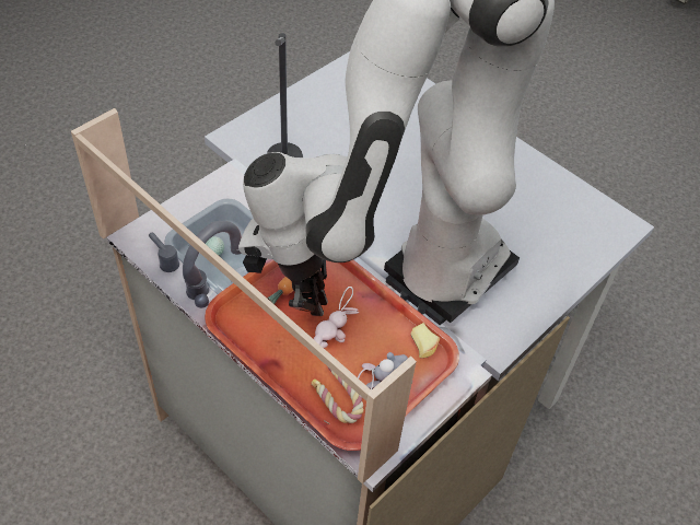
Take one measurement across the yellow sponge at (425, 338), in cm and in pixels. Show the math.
Physical size ≈ 6.0 cm
Edges: (420, 324), (432, 354)
Apparent size = √((432 − 420)² + (354 − 324)²) = 32 px
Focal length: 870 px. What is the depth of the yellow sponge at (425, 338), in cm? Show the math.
Depth = focal length × physical size / apparent size = 870 × 6.0 / 32 = 163.1 cm
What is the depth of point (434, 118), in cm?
137.9
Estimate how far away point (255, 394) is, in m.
1.610
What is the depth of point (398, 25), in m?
1.086
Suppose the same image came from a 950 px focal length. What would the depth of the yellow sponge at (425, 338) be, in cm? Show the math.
Depth = focal length × physical size / apparent size = 950 × 6.0 / 32 = 178.1 cm
